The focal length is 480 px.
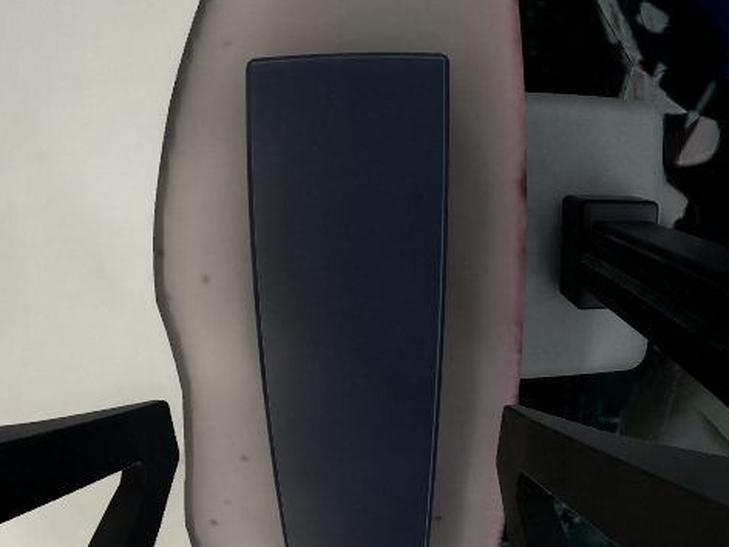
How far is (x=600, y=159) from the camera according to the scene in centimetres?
65.6

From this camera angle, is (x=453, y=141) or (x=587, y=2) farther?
(x=587, y=2)

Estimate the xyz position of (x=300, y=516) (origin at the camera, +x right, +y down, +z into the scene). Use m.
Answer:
(-0.014, 0.053, 0.095)

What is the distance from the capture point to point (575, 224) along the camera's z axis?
0.624m

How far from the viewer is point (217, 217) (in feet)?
0.355

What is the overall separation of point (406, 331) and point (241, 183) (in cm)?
5.2

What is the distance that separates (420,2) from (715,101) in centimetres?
104.9

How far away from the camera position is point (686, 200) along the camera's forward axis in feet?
2.710

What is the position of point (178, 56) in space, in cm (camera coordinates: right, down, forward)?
(-4.2, -5.0, 9.6)

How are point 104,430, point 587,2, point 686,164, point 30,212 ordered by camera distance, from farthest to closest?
point 686,164, point 587,2, point 30,212, point 104,430

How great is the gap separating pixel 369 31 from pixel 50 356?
122 mm

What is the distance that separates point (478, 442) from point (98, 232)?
112mm

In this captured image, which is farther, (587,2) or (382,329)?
(587,2)

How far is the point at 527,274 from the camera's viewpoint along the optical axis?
70.6 centimetres

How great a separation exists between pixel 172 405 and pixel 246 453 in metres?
0.025

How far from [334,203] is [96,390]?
0.306ft

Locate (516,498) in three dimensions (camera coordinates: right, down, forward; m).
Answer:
(0.026, 0.039, 0.073)

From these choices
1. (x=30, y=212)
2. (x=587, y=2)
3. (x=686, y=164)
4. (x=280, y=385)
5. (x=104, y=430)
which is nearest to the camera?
(x=104, y=430)

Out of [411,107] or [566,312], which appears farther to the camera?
[566,312]

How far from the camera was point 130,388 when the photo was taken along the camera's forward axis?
0.117 m

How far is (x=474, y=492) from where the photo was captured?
0.403 feet

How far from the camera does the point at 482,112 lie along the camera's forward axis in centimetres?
9.9

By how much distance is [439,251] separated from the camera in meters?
0.079
